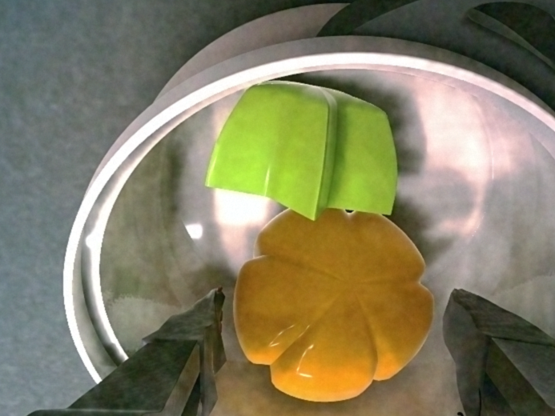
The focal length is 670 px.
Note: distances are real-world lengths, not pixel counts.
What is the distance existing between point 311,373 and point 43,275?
0.10 m

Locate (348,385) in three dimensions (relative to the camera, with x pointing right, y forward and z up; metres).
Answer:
(0.017, 0.159, -0.042)

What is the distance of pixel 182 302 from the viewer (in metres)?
0.19

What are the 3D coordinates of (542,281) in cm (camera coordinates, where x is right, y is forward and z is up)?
(6.7, 16.7, -1.8)

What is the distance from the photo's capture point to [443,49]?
11.8cm

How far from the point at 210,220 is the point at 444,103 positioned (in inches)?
2.88

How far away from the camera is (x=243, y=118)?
0.495 feet

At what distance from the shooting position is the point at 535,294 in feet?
0.56

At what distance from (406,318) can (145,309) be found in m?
0.07

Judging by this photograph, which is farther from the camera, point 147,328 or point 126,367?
point 147,328

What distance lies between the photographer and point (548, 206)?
164 mm

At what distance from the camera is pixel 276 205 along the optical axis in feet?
0.63

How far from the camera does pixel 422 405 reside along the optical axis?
18.0cm

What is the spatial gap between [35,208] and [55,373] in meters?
0.07

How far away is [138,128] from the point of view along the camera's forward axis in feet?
0.39

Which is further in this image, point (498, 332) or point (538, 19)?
point (538, 19)

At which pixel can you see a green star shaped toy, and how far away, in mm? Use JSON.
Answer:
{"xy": [354, 161], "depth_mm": 154}

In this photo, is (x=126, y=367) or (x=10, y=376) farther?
(x=10, y=376)
